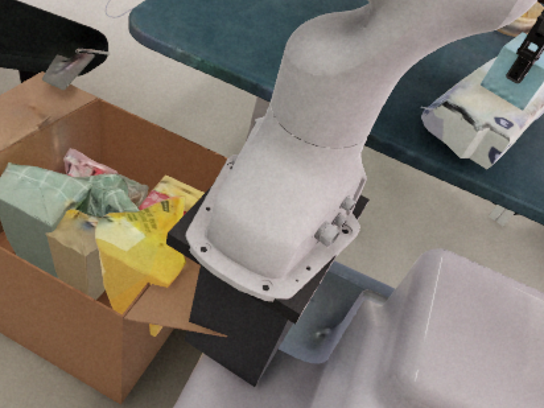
As seen in the photo, which lies farther from the camera: the chair located at column 12, row 28 or the point at column 276, row 297?
Answer: chair located at column 12, row 28
I'm wondering how far the light blue cube block located at column 526, row 95 is from the point at column 24, row 137. (Unit: m)
Answer: 0.933
Is the light blue cube block located at column 526, row 95 nearer the camera than the point at column 79, row 313 is?
Answer: yes
In terms of distance to the camera, which is greater: the point at column 446, row 320 or the point at column 24, row 137?
Answer: point at column 24, row 137
